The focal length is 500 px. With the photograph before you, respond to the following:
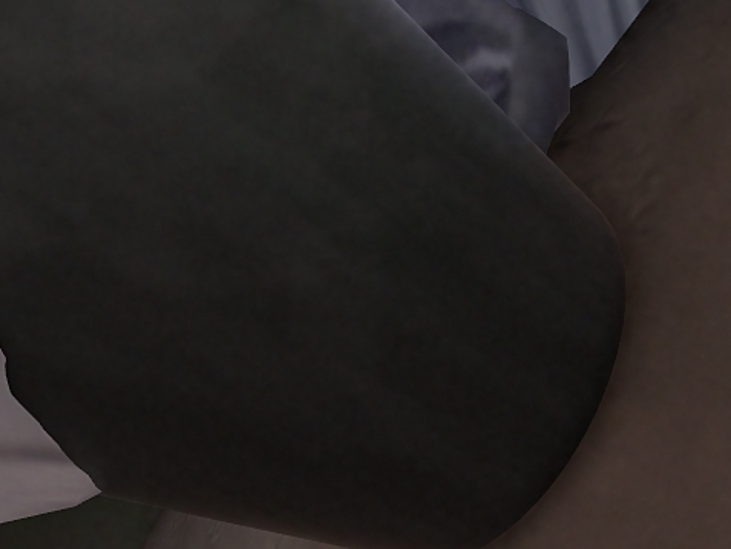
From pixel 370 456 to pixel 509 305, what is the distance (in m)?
0.050

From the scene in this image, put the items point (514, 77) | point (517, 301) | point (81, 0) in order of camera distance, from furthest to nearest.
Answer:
point (514, 77)
point (517, 301)
point (81, 0)

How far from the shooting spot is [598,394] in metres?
0.130

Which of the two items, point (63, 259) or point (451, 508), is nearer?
point (63, 259)

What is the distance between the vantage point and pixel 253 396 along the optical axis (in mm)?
106

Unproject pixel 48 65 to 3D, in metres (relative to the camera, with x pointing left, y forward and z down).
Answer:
(0.046, 0.087, -0.031)

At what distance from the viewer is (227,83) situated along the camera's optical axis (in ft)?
0.318

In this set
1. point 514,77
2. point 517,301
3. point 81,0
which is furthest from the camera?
point 514,77

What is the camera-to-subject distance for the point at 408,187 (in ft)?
0.363

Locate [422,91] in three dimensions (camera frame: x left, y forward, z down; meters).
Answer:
(-0.016, 0.122, -0.043)

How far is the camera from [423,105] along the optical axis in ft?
0.395

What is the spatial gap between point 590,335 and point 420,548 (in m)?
0.082

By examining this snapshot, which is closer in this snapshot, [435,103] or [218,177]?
[218,177]

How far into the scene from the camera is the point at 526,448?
0.410 ft

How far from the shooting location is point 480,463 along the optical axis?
123mm

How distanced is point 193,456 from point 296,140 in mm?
71

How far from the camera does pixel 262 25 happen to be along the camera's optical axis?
10.2cm

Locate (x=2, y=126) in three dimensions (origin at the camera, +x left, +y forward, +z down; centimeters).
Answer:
(5.2, 8.6, -2.1)

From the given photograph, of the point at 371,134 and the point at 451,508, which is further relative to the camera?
the point at 451,508

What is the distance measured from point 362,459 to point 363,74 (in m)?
0.087

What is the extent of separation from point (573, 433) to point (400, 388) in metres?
0.055

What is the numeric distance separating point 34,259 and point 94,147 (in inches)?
0.82

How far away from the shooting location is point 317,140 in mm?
103
